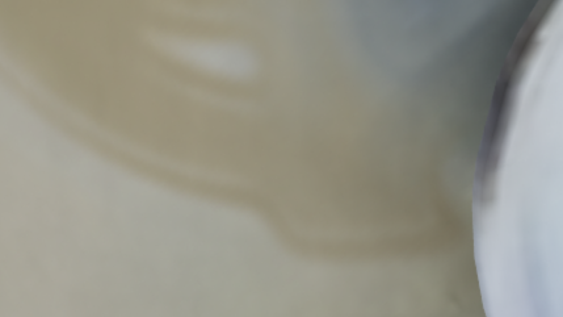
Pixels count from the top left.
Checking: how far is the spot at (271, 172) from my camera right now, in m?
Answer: Roughly 0.267 metres
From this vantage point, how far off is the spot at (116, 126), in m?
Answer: Roughly 0.283 metres
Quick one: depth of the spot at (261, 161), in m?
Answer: Roughly 0.268 metres
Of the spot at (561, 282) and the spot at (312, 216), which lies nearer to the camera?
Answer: The spot at (561, 282)
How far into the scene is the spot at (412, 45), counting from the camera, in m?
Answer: Roughly 0.242 metres
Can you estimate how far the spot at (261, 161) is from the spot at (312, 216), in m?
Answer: Roughly 0.013 metres
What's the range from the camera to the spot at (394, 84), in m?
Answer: Roughly 0.247 metres
